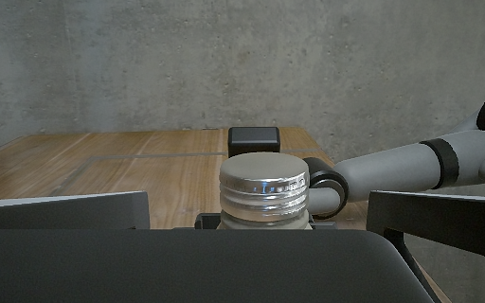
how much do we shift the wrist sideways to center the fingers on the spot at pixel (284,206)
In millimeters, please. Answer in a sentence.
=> The left/right displacement of the spot at pixel (284,206) relative to the tool tip is 11 mm to the right.
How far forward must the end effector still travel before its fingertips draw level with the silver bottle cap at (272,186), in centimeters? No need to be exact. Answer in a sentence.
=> The remaining forward travel before the fingers are even with the silver bottle cap at (272,186) is 2 cm.
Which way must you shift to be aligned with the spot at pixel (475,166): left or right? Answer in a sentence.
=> Relative to the end effector, the spot at pixel (475,166) falls on the right.
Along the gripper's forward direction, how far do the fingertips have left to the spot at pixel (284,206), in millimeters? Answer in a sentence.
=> The approach depth from the fingertips to the spot at pixel (284,206) is about 23 mm.
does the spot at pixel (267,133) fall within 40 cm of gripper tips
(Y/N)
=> Y
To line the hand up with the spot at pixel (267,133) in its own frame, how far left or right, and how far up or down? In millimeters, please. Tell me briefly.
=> Shift 15 mm to the right and 22 mm down.
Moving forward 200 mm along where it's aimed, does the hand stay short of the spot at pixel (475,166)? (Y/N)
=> Y
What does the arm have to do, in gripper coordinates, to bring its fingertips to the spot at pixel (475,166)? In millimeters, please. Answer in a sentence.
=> Shift 276 mm to the right, 99 mm down and 326 mm forward.
